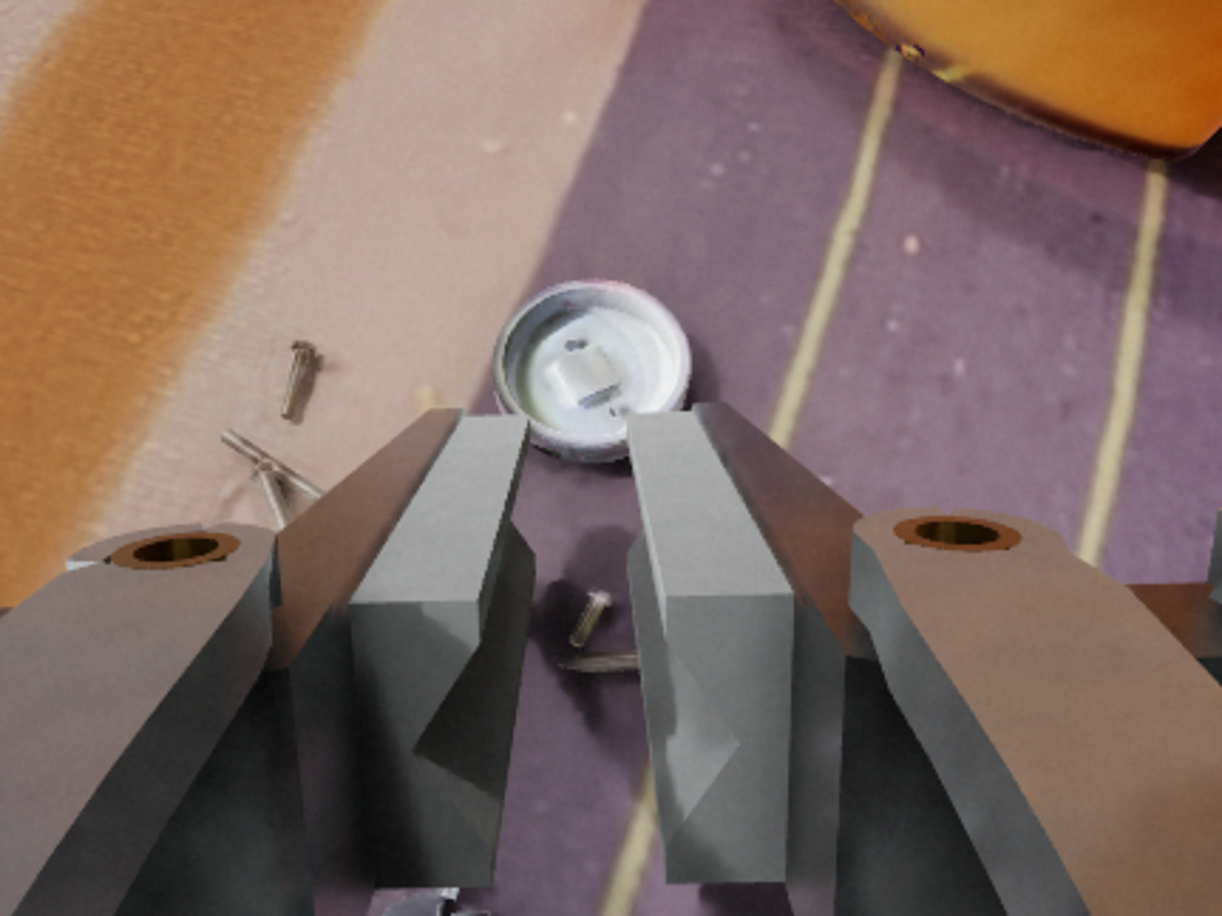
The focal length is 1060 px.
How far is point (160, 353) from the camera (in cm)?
15.5
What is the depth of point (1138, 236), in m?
0.161
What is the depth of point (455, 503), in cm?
8.3
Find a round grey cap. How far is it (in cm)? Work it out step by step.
Location: (596, 355)
Opposite edges: (494, 371), (691, 371)
Size in the image = 691 − 494 = 197 px
Actual size ≈ 2.7 cm
Depth = focal length × actual size / size in the image = 1060 × 2.7 / 197 = 14.5 cm
